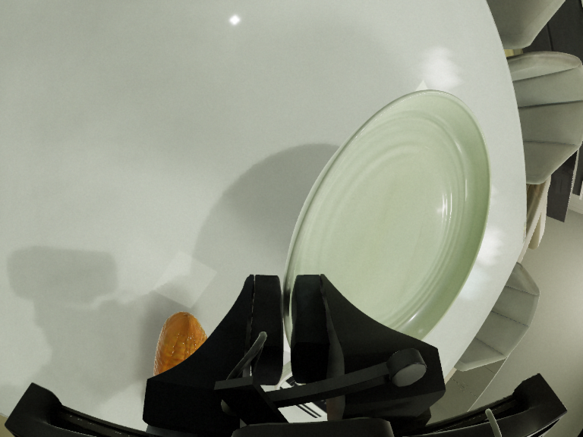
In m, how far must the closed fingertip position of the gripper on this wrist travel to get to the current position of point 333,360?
0.05

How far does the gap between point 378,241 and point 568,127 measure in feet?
3.12

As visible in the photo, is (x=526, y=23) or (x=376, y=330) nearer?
(x=376, y=330)

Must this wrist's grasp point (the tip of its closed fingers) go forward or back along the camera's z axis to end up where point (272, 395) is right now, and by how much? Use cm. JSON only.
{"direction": "back", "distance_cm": 7.3}

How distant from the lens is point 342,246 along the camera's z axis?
0.480ft

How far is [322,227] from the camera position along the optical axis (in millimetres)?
136

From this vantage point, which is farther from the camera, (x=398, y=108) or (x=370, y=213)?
(x=370, y=213)

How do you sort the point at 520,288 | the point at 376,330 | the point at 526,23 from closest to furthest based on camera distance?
1. the point at 376,330
2. the point at 526,23
3. the point at 520,288

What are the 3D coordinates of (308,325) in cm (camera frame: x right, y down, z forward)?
(0.5, 3.4, 8.2)

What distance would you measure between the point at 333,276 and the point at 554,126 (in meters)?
0.96

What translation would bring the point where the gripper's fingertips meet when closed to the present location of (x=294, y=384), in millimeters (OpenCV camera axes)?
(5, 130, 119)

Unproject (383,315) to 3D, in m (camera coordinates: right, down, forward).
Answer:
(0.071, 0.075, 0.194)

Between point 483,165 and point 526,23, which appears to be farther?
point 526,23

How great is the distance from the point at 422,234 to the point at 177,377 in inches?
7.02

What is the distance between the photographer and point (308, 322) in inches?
3.30

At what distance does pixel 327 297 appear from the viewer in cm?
9.3

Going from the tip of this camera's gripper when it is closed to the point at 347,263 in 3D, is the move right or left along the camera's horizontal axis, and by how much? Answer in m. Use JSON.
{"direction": "right", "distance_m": 0.034}

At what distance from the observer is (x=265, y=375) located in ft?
0.27

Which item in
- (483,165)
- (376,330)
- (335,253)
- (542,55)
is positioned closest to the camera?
(376,330)

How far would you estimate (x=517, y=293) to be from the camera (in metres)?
0.77

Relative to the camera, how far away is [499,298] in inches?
32.56

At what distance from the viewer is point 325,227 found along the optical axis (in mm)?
137

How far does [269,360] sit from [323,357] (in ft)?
0.06

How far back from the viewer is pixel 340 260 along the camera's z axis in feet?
0.49

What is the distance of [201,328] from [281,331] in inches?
4.41

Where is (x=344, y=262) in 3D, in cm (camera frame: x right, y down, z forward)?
(3.0, 2.5, 15.1)

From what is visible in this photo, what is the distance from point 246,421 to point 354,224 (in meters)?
0.12
